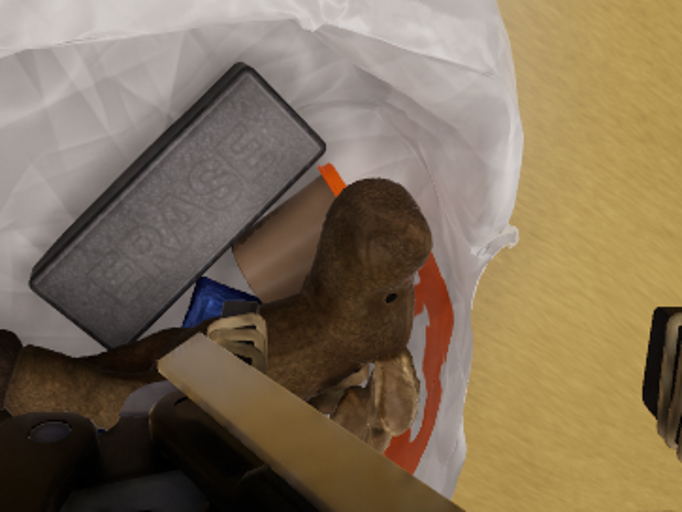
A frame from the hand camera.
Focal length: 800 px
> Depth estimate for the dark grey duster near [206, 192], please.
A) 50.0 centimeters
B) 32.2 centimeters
B)
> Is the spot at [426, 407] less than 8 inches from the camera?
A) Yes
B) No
B)
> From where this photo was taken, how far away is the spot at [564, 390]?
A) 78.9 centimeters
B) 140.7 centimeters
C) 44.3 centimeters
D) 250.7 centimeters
C)
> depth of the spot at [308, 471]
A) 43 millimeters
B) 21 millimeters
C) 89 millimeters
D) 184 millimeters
C)
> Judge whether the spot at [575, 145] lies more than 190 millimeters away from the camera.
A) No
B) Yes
B)
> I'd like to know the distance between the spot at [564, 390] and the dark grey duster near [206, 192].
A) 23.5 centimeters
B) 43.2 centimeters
A)
